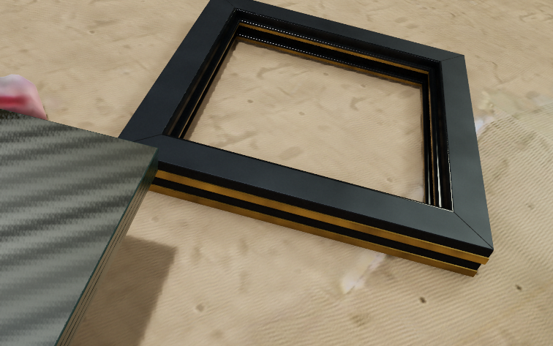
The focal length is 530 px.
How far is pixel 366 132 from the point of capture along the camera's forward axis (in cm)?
37.6

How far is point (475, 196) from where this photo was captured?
1.008 ft

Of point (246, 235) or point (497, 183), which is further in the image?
point (497, 183)

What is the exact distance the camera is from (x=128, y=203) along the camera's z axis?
0.586ft

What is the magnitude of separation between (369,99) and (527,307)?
187mm

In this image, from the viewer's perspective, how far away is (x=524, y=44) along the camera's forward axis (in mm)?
529

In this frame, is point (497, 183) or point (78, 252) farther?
point (497, 183)

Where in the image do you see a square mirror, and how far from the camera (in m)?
(152, 167), 0.198 m

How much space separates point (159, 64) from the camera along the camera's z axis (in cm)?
39.1

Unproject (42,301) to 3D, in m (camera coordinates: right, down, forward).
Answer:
(-0.065, 0.035, 0.148)

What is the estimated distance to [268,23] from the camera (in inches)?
16.59

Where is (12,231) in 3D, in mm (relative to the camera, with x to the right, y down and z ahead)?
(-80, 18, 162)

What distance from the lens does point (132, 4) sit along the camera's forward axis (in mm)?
446

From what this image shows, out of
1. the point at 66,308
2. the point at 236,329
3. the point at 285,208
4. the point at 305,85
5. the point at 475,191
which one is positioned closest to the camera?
the point at 66,308

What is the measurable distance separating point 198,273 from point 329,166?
0.12 meters

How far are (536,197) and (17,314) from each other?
0.33 meters

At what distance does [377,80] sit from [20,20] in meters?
0.28

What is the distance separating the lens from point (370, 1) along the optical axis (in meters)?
0.54
